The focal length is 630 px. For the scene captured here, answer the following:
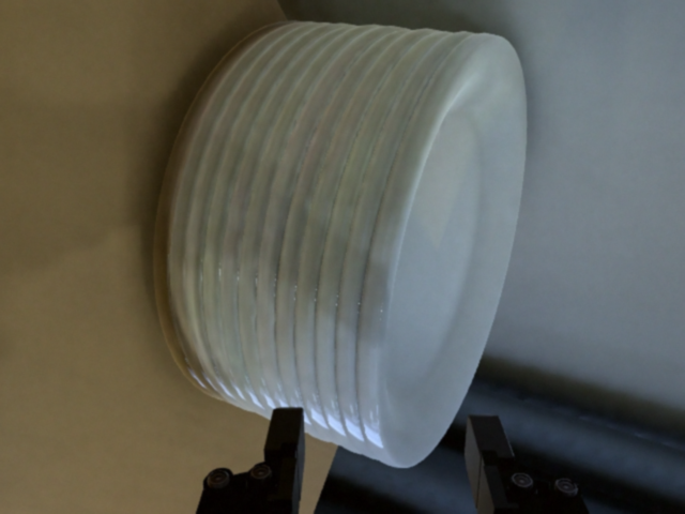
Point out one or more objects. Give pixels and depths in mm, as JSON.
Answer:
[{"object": "white plate", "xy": [478, 177], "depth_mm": 343}]

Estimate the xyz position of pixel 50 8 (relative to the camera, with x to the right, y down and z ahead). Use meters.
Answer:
(-0.097, -0.083, 0.210)

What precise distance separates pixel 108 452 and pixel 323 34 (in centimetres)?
20.6

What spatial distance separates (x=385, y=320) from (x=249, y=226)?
6.1 centimetres

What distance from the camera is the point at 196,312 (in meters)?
0.252

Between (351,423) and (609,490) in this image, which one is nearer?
(351,423)

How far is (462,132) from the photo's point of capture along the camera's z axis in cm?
30.0

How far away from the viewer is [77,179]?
0.769ft

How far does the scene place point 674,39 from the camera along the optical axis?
270mm

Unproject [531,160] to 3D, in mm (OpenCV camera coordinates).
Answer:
(117, -60, 393)

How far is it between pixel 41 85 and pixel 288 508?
0.161 meters

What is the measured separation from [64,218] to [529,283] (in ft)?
1.435

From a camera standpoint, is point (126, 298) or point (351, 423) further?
point (126, 298)

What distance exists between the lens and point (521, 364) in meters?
0.836

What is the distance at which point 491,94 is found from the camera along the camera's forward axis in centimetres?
30.1

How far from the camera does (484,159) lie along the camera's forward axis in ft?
1.116

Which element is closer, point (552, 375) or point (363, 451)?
point (363, 451)

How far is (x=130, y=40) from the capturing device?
24.2cm
